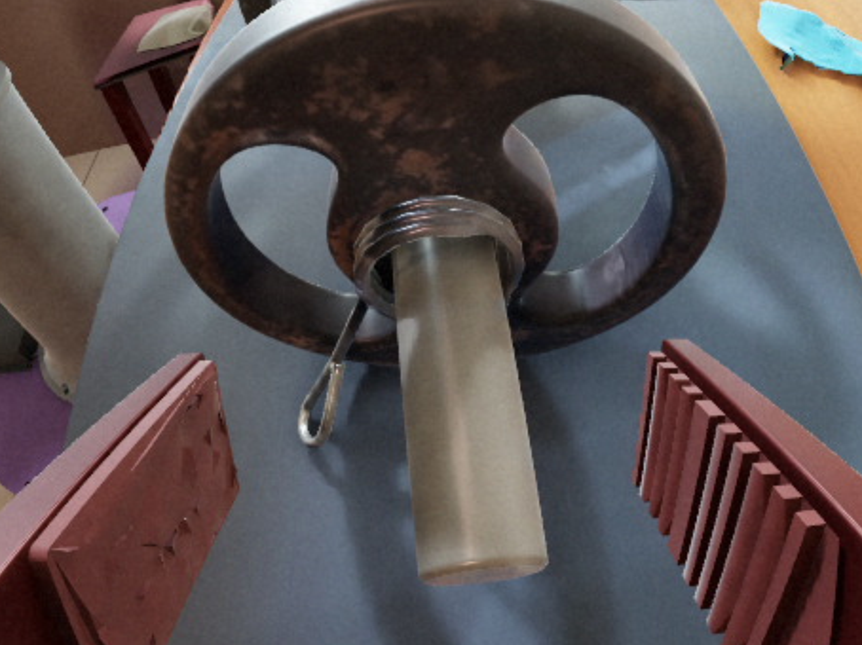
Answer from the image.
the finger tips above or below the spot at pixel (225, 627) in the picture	Above.
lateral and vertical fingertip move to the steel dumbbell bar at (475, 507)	7 millimeters right, 27 millimeters down.
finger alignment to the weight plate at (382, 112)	10 millimeters left, 44 millimeters up.
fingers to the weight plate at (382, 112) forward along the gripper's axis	49 millimeters.
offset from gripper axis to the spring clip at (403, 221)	7 millimeters left, 20 millimeters up.
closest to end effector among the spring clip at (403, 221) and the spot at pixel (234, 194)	The spring clip at (403, 221).
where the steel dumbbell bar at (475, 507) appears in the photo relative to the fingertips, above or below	Below.
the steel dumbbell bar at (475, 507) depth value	109 millimeters.
